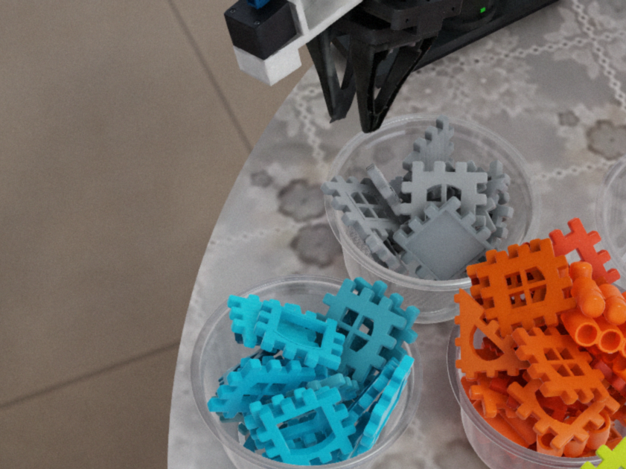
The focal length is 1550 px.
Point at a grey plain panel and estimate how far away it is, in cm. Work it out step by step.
Pixel: (436, 252)
Edges: (418, 265), (474, 215)
Size in pixels = √((474 − 418)² + (265 − 215)²) = 75 px
True size ≈ 5.0 cm
Distance from the camera = focal length × true size / size in pixels = 1550 × 5.0 / 75 = 103.3 cm
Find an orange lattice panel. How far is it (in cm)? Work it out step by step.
Pixel: (560, 381)
Edges: (534, 327), (585, 402)
Size in pixels = √((585 − 534)² + (402 − 327)²) = 91 px
True size ≈ 5.5 cm
Distance from the camera = focal length × true size / size in pixels = 1550 × 5.5 / 91 = 93.7 cm
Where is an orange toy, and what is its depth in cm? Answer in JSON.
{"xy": [597, 300], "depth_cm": 91.1}
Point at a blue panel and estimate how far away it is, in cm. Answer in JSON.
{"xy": [381, 409], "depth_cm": 90.7}
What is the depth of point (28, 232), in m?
2.004
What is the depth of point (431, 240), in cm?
99.3
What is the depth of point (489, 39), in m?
1.203
